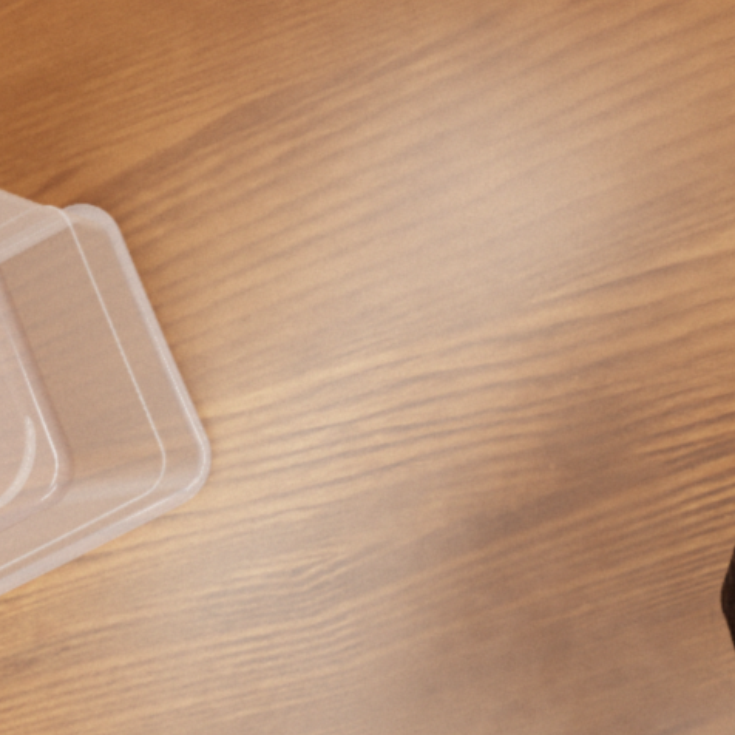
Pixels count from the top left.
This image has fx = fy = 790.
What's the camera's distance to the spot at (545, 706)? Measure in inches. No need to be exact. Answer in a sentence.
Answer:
The spot at (545, 706) sits 12 in from the camera.
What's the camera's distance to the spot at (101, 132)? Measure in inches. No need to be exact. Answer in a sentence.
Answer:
The spot at (101, 132) sits 13 in from the camera.
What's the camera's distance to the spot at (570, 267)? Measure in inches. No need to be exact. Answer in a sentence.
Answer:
The spot at (570, 267) sits 12 in from the camera.
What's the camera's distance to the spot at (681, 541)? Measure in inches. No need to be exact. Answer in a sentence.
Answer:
The spot at (681, 541) sits 12 in from the camera.
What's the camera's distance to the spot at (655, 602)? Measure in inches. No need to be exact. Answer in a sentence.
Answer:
The spot at (655, 602) sits 12 in from the camera.
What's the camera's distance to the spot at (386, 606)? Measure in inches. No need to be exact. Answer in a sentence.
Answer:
The spot at (386, 606) sits 12 in from the camera.
